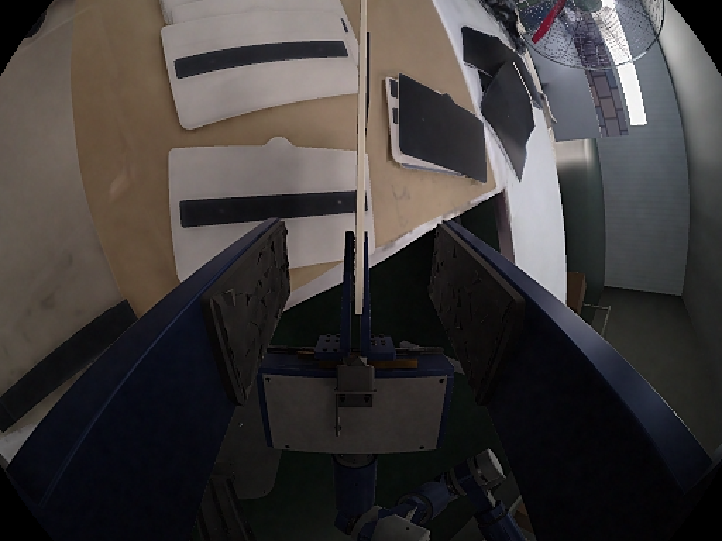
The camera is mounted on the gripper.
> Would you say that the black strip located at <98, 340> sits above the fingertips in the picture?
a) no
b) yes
a) no
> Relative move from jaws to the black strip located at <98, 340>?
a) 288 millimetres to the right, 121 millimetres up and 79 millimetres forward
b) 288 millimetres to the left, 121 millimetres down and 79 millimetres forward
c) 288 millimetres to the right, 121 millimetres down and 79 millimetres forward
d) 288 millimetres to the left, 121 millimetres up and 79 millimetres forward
b) 288 millimetres to the left, 121 millimetres down and 79 millimetres forward
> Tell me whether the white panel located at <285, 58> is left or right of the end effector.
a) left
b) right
a) left
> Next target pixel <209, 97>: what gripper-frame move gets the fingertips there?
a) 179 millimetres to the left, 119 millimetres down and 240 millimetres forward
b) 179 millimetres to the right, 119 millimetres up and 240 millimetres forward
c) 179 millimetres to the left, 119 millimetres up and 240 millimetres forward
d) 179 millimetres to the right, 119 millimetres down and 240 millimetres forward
c) 179 millimetres to the left, 119 millimetres up and 240 millimetres forward
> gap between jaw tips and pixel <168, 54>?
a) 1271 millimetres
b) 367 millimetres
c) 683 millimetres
b) 367 millimetres
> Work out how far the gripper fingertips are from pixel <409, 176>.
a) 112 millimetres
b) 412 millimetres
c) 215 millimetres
b) 412 millimetres
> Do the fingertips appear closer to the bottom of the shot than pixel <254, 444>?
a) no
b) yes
a) no
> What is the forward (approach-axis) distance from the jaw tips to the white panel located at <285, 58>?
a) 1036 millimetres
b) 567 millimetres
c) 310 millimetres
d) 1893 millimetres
c) 310 millimetres
